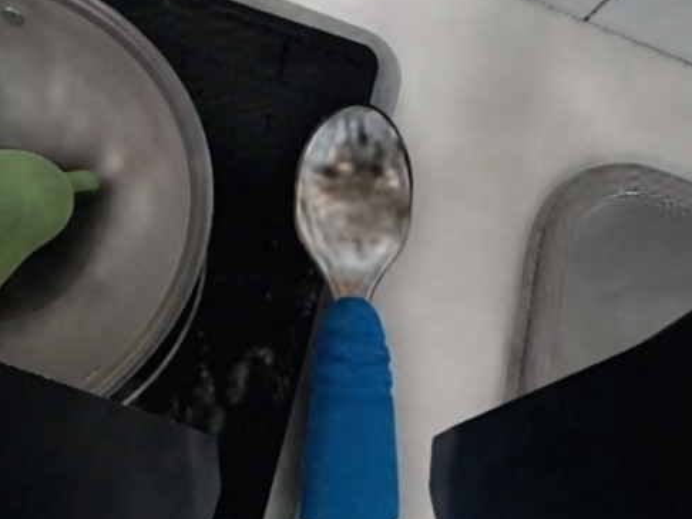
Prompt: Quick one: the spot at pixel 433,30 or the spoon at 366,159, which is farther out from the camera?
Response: The spot at pixel 433,30, I'd say.

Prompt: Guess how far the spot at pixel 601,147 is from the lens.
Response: That's 16.6 cm.

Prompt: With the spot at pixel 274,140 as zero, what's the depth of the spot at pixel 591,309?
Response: The spot at pixel 591,309 sits 9.1 cm further back.

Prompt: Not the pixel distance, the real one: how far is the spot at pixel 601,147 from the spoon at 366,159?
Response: About 8.4 cm, straight-line.

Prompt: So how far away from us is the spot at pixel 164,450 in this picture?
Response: That's 6.3 cm.

